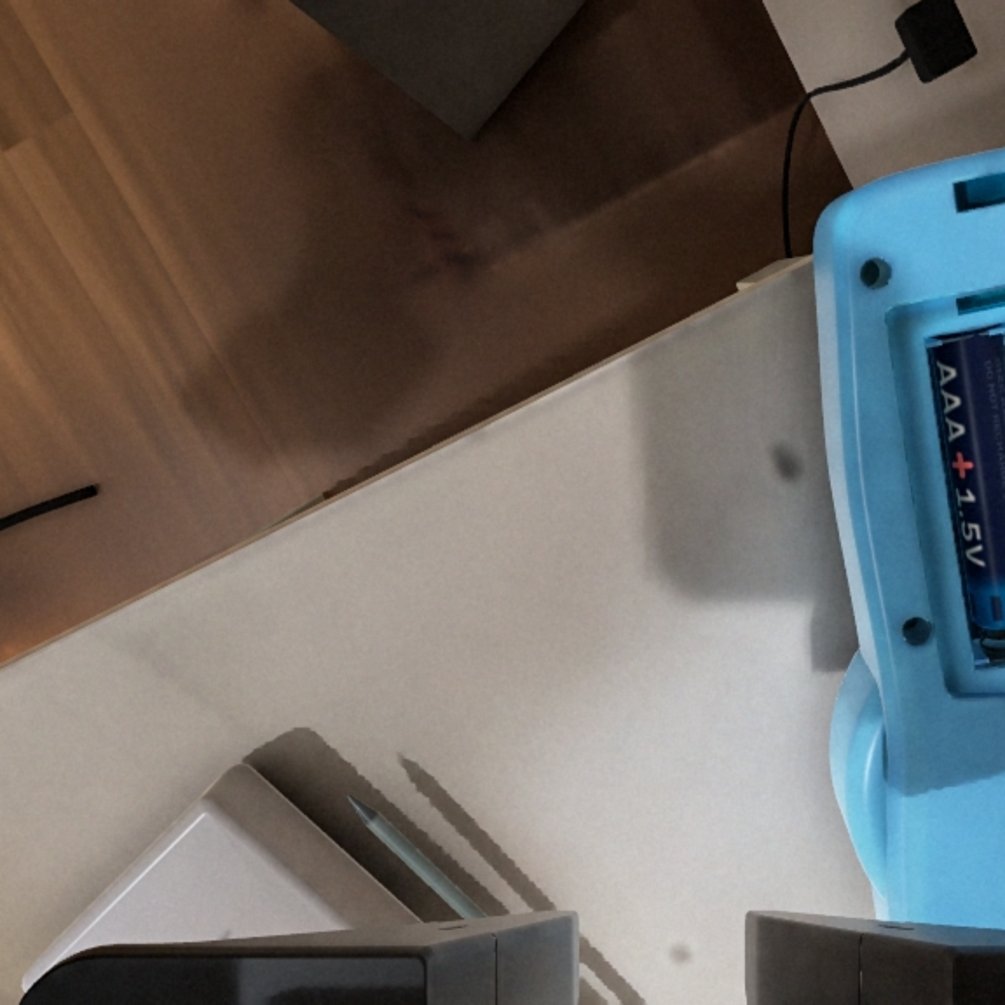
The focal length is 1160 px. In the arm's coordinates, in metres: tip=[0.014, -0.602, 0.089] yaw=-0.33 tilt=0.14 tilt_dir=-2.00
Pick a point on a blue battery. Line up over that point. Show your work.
Blue battery: pixel (983, 541)
Going straight down, the gripper lands at: (657, 754)
Gap right in the picture ≈ 0.048 m
Gap up in the picture ≈ 0.045 m
Picture right, in the arm's axes = (cos(yaw), sin(yaw)) = (cos(-0.33), sin(-0.33)) = (0.946, -0.324)
Picture up, in the arm's axes = (-sin(yaw), cos(yaw)) = (0.324, 0.946)
Move = gap right * picture right + gap up * picture up = 0.048 * (0.946, -0.324) + 0.045 * (0.324, 0.946) = (0.060, 0.027) m
New position = tip + move = (0.014, -0.602) + (0.060, 0.027) = (0.074, -0.575) m
Distance to move = sqrt(0.060^2 + 0.027^2) = 0.066 m
Lined up before the move (within 0.02 m)? 0.066 >= 0.02, so no
